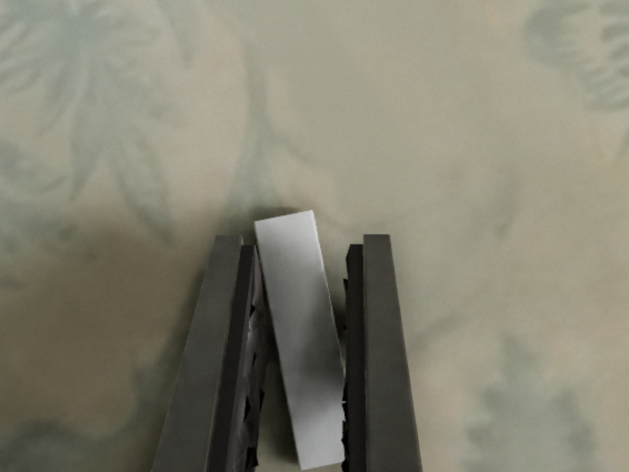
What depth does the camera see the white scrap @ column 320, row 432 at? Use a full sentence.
Relative to the camera, the white scrap @ column 320, row 432 sits at a depth of 12.4 centimeters.
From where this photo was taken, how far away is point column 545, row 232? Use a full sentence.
The distance from the camera to point column 545, row 232 is 13.1 centimeters.
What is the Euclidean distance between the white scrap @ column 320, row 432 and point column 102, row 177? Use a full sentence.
From the white scrap @ column 320, row 432 to point column 102, row 177 it is 6.0 centimeters.
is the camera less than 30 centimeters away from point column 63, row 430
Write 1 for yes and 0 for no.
1
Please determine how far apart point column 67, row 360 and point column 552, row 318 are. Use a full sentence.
The distance separating point column 67, row 360 and point column 552, row 318 is roughly 8.5 centimeters.
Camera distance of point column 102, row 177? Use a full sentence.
In camera coordinates, point column 102, row 177 has a depth of 13.7 centimeters.
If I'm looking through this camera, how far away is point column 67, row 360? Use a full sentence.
The range from the camera to point column 67, row 360 is 13.3 centimeters.
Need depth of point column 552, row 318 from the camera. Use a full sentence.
Point column 552, row 318 lies at roughly 12.9 centimeters from the camera.
